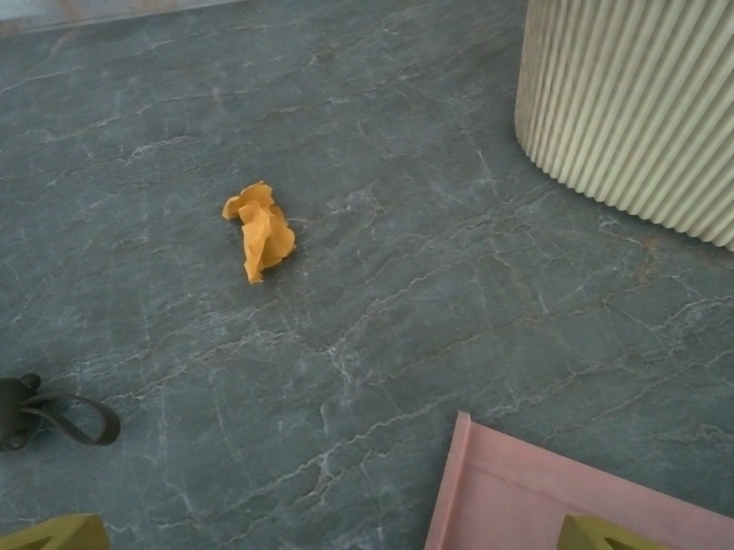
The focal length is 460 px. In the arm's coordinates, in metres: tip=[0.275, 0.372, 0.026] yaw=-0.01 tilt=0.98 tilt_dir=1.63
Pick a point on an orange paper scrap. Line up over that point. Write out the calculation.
Orange paper scrap: pixel (260, 242)
Where the gripper would land: (370, 525)
Gap right in the picture ≈ -0.046 m
Gap up in the picture ≈ 0.112 m
Picture right, in the arm's axes = (cos(yaw), sin(yaw)) = (cos(-0.01), sin(-0.01)) = (1.000, -0.010)
Picture up, in the arm's axes = (-sin(yaw), cos(yaw)) = (0.010, 1.000)
Move = gap right × picture right + gap up × picture up = -0.046 × (1.000, -0.010) + 0.112 × (0.010, 1.000) = (-0.045, 0.112) m
Goal = tip + move = (0.275, 0.372) + (-0.045, 0.112) = (0.230, 0.484) m
Distance to move = √((-0.045)² + 0.112²) = 0.121 m
Lined up already (within 0.02 m)? 0.121 ≥ 0.02, so no
